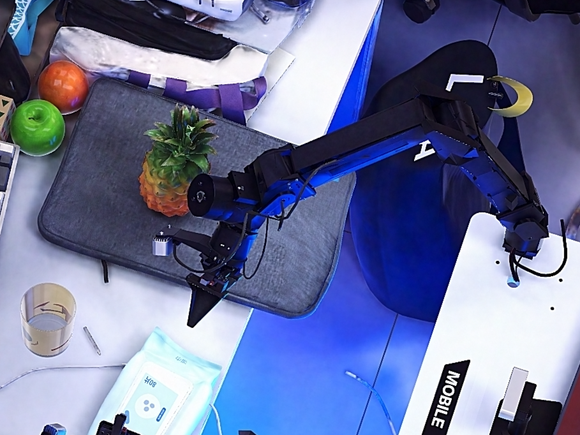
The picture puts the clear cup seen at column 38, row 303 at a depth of 455 cm.
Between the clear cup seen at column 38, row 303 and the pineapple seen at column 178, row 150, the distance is 30 cm.
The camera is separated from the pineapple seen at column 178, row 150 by 455 cm.
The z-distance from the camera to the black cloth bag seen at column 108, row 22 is 479 cm.
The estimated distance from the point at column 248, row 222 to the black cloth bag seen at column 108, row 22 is 52 cm.
